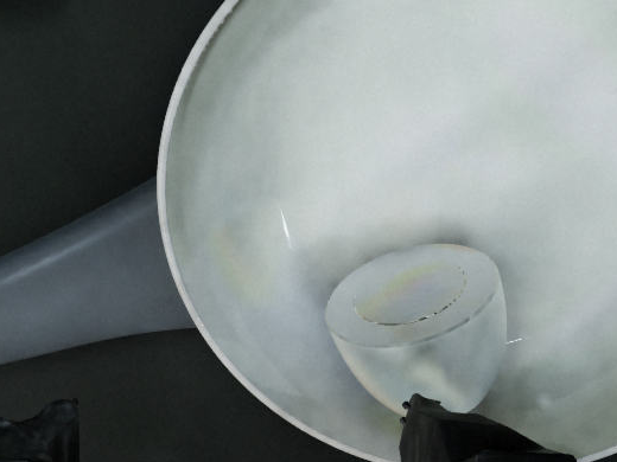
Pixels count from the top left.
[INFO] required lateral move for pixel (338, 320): right
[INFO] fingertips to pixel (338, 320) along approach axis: 0.053 meters
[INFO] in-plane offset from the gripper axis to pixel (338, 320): 0.020 meters to the right, then 0.015 meters down
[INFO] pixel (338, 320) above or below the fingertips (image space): above
